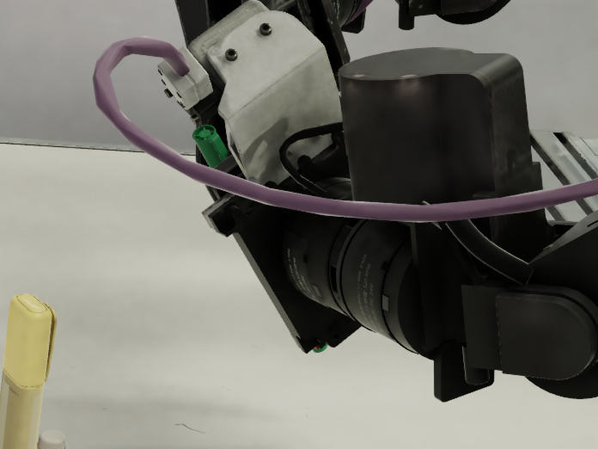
What would the yellow highlighter cap seen at [26, 341] measure tip to tip? Roughly is fine. Reply in plain English.
Estimated 4 centimetres.
is the yellow highlighter cap seen at [26, 341] thinner than 4 centimetres across
Return a boolean.
True
how far away is the green pen cap seen at [209, 141] from the yellow highlighter cap seen at [26, 341]
Roughly is fine. Reply in plain English.
Just about 14 centimetres.
